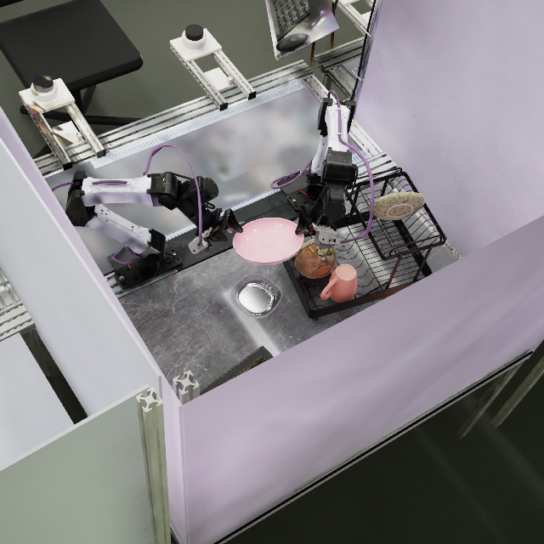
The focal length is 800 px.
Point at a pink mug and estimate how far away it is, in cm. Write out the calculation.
Pixel: (338, 292)
Edges: (330, 278), (355, 293)
Size in the image = sqrt((355 - 330)**2 + (293 - 278)**2) = 29 px
Physical size ~ 8.7 cm
Depth = focal length * physical size / size in the image = 800 * 8.7 / 29 = 240.0 cm
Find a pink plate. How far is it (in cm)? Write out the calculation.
Pixel: (268, 249)
Edges: (232, 241), (303, 241)
Size in the image = 303 - 232 = 71 px
Physical size ~ 19.8 cm
Depth = focal length * physical size / size in the image = 800 * 19.8 / 71 = 223.1 cm
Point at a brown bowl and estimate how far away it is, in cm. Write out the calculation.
Pixel: (311, 262)
Edges: (295, 258), (335, 263)
Size in the image = sqrt((335 - 295)**2 + (263 - 258)**2) = 40 px
Physical size ~ 12.1 cm
Depth = focal length * physical size / size in the image = 800 * 12.1 / 40 = 242.0 cm
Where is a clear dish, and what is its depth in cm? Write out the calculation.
Pixel: (252, 289)
Edges: (238, 281), (274, 310)
Size in the image = sqrt((274 - 238)**2 + (310 - 281)**2) = 46 px
Physical size ~ 14.1 cm
Depth = focal length * physical size / size in the image = 800 * 14.1 / 46 = 245.2 cm
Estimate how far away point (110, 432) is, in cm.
122.6
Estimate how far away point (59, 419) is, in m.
2.109
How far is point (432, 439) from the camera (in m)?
3.003
